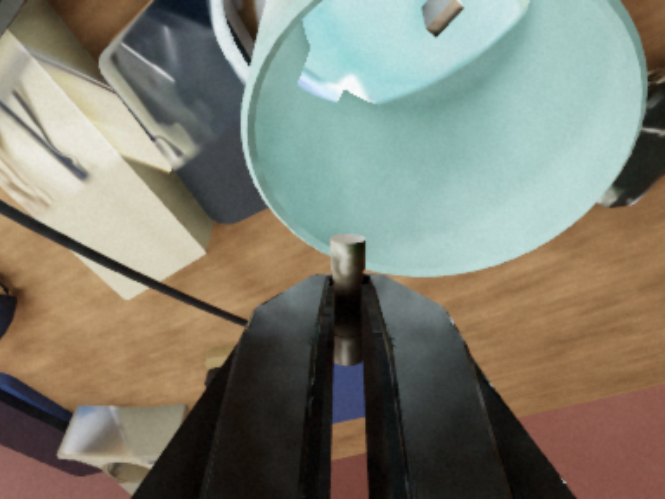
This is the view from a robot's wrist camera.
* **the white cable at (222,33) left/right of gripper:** left
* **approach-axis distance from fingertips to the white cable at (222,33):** 115 mm
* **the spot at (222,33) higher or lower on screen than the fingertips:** higher
